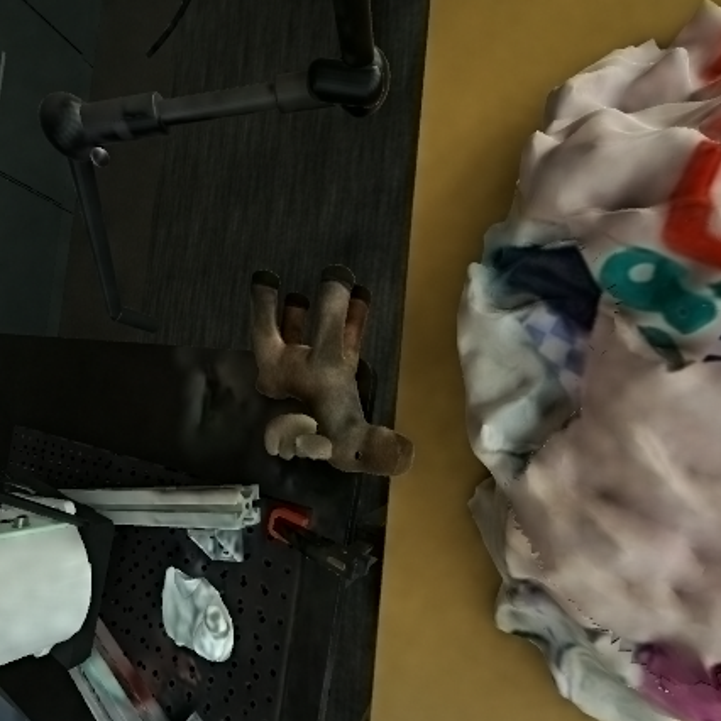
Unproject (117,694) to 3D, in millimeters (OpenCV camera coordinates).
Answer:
(-277, 381, 314)

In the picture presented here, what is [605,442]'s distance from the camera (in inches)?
8.51

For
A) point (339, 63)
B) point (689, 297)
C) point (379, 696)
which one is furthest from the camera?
point (379, 696)

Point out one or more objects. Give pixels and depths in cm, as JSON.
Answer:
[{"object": "brown stuffed toy", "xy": [371, 451], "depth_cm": 26.8}, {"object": "white cloth", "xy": [185, 603], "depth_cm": 33.9}, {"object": "crumpled cloth", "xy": [539, 324], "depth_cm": 24.8}]

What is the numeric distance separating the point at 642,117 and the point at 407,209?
1.058m

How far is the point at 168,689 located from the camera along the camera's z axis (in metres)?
0.330

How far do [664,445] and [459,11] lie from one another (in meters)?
0.443

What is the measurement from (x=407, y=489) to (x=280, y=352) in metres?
0.175

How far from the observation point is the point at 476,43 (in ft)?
1.324

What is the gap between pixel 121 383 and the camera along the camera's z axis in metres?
0.478

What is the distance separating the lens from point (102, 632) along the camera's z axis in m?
0.368

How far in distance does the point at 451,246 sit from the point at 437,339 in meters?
0.089

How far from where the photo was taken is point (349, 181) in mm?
1351

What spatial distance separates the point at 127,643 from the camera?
0.362m

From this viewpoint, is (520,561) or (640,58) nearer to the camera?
(520,561)

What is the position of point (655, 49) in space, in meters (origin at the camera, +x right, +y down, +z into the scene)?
(0.215, -0.226, 0.341)

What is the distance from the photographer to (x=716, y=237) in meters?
0.181

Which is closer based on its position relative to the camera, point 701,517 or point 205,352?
point 701,517
